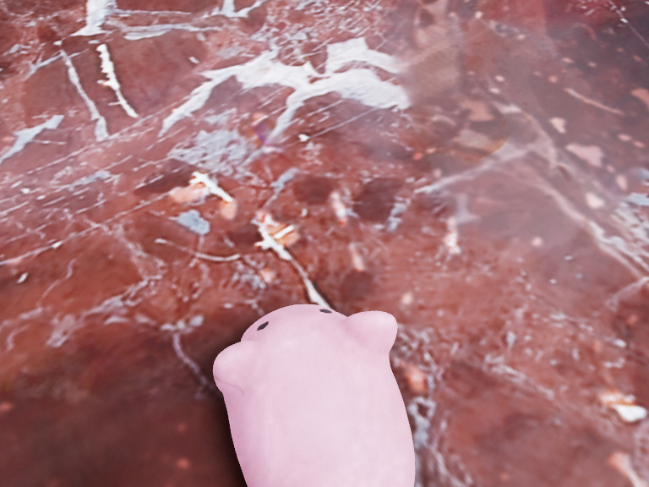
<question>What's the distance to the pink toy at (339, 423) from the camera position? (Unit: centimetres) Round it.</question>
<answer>11cm</answer>
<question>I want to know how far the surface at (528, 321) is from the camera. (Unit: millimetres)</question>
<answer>148mm</answer>
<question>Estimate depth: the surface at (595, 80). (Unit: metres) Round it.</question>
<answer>0.19m</answer>
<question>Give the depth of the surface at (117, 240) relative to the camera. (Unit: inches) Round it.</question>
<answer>6in</answer>
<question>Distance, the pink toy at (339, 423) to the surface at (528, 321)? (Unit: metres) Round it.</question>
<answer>0.06m</answer>
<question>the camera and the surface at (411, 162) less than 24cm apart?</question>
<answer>yes</answer>
